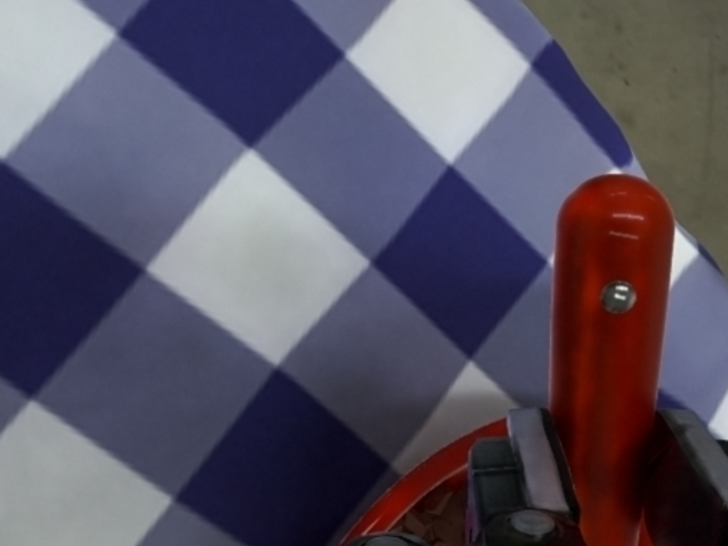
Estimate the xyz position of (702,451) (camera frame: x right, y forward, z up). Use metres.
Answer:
(0.050, 0.143, -0.026)

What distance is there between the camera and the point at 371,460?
0.934 ft

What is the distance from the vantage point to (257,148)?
272 millimetres

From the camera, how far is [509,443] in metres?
0.155

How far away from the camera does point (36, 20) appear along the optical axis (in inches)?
9.86

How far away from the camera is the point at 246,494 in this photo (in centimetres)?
27.0

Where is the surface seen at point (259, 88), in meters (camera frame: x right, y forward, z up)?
(-0.028, 0.272, 0.050)

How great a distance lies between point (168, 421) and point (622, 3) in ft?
3.627

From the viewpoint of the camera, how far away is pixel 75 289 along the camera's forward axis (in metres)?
0.253

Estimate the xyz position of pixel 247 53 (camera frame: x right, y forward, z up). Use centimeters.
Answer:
(-3.1, 27.1, 5.9)

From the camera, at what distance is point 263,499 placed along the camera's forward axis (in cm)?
27.2

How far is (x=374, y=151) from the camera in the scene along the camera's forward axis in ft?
0.937

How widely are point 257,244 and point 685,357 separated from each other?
15.5 centimetres

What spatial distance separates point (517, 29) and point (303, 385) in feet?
0.417

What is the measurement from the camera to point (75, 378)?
25.3cm

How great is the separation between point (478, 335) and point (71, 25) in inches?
5.59
